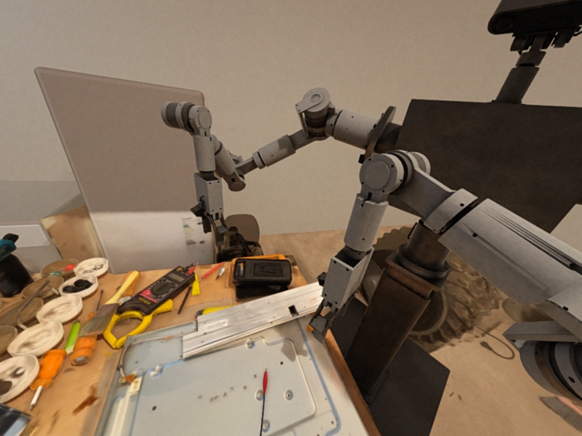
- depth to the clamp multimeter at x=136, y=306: 51.5 cm
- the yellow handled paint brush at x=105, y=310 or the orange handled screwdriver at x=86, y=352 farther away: the yellow handled paint brush
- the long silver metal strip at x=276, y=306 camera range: 54.6 cm
